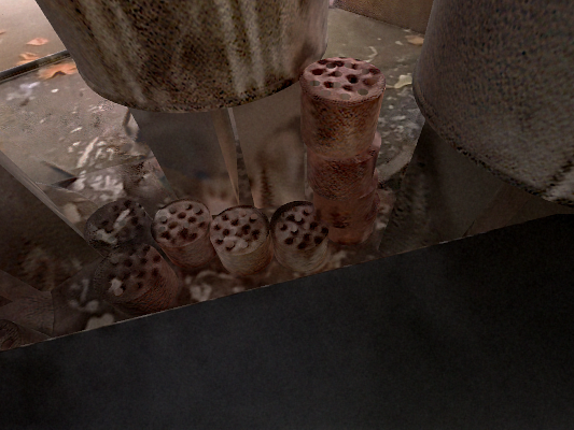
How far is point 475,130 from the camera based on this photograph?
27.8 centimetres

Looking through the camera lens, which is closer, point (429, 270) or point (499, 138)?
point (429, 270)

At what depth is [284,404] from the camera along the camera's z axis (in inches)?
7.72

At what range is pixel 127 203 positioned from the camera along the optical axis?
0.585m

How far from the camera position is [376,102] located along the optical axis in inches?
13.96

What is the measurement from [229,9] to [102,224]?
426 millimetres

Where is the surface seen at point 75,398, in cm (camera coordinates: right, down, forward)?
(-13.3, 11.6, 20.7)

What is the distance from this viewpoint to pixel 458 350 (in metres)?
0.206

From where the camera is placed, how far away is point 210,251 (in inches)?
22.85

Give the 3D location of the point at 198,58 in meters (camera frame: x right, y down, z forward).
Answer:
(-0.089, -0.160, 0.328)

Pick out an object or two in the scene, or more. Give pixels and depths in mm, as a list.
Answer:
- honeycomb briquette [141,271]: 504 mm

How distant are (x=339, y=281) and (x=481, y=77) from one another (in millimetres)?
202

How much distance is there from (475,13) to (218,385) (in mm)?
328

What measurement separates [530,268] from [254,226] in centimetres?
39.1

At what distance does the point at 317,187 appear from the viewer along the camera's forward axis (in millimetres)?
462

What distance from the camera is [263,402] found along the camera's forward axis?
19.8cm

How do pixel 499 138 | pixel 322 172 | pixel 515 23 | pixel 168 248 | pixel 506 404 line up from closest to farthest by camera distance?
pixel 506 404
pixel 515 23
pixel 499 138
pixel 322 172
pixel 168 248

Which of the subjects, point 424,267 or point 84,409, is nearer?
point 84,409
